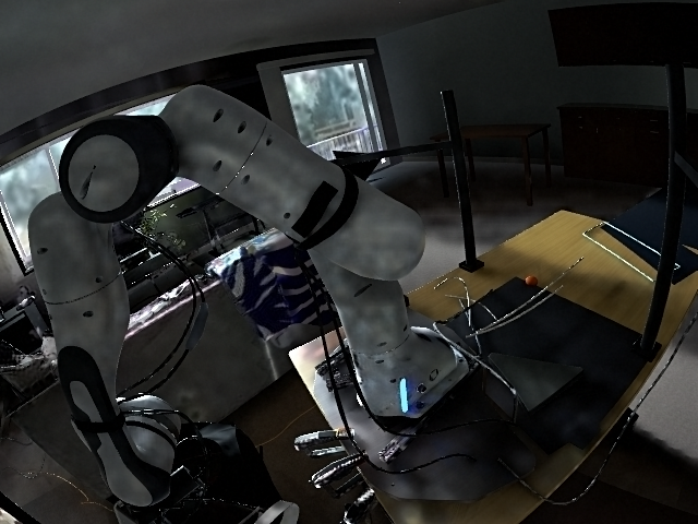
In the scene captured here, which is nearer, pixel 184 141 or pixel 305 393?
pixel 184 141

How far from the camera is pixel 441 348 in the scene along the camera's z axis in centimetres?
61.2

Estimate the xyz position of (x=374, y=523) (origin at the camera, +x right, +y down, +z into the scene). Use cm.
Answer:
(9.4, 95.5, 105.4)

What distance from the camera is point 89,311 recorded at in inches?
12.55

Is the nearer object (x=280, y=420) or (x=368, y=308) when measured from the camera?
(x=368, y=308)

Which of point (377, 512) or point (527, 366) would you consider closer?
point (527, 366)

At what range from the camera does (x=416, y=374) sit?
0.576 metres

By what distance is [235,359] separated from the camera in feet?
4.943

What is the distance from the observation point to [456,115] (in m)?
0.869

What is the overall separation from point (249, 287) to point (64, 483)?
1.733 m

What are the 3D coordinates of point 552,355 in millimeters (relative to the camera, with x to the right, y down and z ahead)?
(436, 200, 658)

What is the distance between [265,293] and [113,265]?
3.706 ft

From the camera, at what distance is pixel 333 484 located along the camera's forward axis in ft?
4.107

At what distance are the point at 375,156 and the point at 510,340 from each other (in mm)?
613

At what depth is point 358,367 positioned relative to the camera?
0.587 metres

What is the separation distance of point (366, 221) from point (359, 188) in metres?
0.047

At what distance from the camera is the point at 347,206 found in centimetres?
40.1
